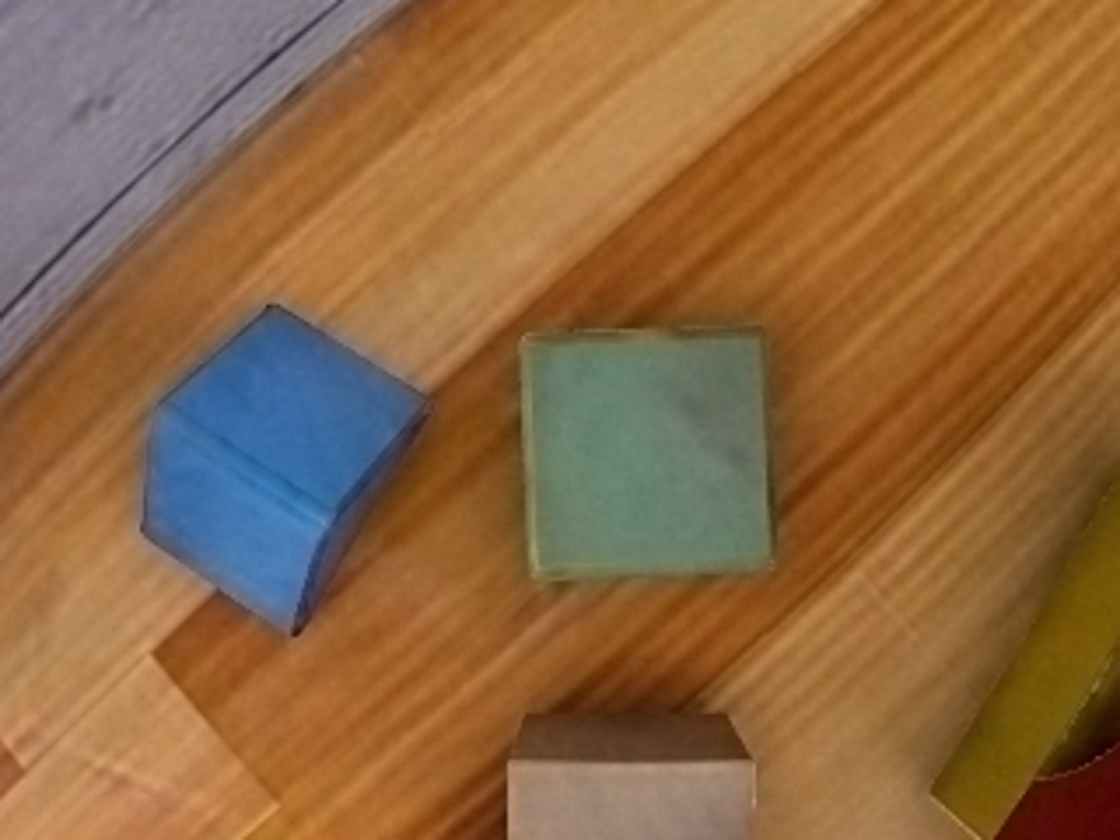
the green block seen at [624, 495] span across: 2.9 cm
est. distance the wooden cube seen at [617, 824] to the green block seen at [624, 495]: 3.9 cm
